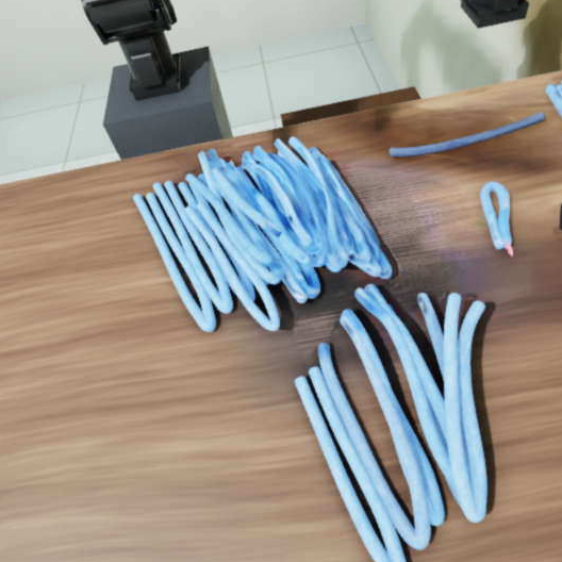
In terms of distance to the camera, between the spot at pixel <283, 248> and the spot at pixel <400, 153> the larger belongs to the spot at pixel <400, 153>.
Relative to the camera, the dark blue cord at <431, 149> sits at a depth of forty-seven centimetres.
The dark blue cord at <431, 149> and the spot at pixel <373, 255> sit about fifteen centimetres from each other.
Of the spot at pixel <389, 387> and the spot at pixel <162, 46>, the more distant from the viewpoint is the spot at pixel <162, 46>.
